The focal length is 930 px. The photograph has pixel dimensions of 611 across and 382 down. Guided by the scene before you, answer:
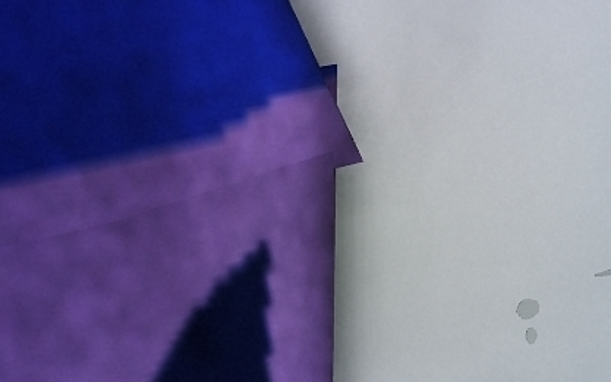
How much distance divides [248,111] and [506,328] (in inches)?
2.15

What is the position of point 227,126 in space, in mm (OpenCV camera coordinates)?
(-9, -7, 104)

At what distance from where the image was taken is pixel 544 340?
0.137m

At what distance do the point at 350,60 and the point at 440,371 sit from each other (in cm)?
4.6

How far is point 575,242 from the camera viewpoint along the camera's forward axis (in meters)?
0.140

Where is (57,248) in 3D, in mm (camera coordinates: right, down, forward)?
(-26, 6, 99)

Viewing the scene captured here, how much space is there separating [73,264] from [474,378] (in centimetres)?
6.2

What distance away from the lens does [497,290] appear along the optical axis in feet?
0.441

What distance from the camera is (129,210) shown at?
0.102 m

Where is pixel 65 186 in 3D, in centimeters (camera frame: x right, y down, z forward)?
(-2.5, 0.0, 9.8)

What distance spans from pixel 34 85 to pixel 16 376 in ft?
0.100

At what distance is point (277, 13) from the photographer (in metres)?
0.108

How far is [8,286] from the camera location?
9.7cm

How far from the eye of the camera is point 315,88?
10.9 centimetres

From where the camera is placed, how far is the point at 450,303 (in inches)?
5.18

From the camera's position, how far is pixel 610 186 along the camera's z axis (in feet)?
0.468

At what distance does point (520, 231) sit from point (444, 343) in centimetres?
2.1

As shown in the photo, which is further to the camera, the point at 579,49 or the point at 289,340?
the point at 579,49

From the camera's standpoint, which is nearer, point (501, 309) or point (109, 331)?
point (109, 331)
